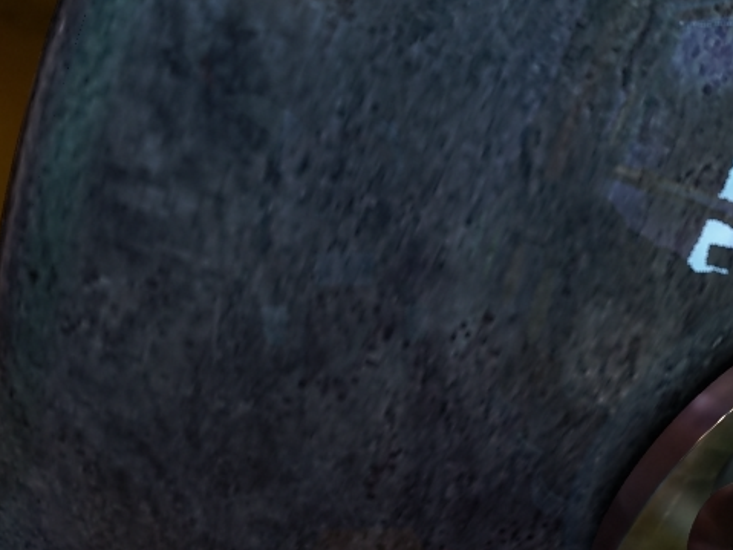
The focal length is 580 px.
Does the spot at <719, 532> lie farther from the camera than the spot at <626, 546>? No.
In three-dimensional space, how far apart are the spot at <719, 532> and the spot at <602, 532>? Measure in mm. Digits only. 63
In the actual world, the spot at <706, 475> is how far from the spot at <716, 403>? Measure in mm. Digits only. 26
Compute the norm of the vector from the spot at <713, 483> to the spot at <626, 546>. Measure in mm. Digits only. 39
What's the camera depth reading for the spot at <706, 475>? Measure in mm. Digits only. 171
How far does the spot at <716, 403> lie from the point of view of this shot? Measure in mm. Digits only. 169
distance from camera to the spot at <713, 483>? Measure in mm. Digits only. 172
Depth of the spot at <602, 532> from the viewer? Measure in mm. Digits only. 192
